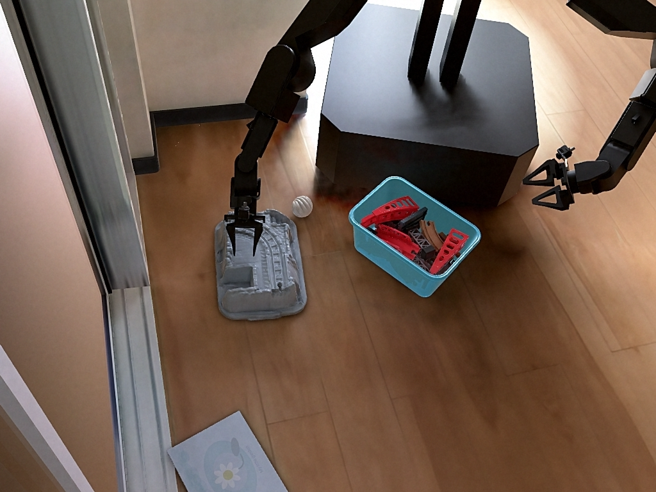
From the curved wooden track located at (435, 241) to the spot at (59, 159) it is 98 centimeters.
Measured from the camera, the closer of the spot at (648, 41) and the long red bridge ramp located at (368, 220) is the long red bridge ramp located at (368, 220).
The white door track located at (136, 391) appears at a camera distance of 160 centimeters.
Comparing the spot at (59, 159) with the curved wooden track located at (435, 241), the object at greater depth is the curved wooden track located at (435, 241).
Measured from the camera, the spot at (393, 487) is 152 centimeters away.
